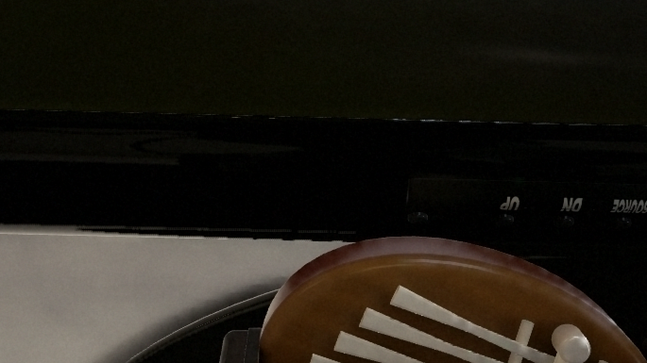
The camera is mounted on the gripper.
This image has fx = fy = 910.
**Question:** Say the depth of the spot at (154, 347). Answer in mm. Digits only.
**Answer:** 298

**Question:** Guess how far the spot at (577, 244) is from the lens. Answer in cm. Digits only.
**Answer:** 21.6

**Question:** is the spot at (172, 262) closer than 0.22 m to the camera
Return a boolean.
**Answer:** false

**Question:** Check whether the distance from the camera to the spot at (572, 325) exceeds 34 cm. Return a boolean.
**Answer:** false

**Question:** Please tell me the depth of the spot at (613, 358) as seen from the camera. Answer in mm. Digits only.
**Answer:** 151

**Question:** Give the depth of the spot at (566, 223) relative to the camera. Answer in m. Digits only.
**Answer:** 0.204

